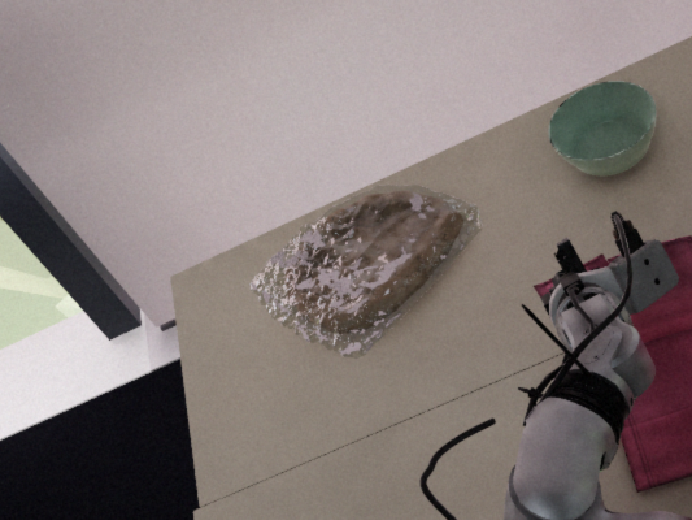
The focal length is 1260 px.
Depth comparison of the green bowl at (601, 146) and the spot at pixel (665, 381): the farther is the green bowl at (601, 146).
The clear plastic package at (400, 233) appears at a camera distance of 1.60m.
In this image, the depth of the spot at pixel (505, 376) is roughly 1.45m.
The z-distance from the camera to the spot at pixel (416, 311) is 1.57m.
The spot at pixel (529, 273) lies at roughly 1.53m from the camera.
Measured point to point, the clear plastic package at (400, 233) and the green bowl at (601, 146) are 0.28m apart.
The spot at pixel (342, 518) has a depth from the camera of 1.42m.
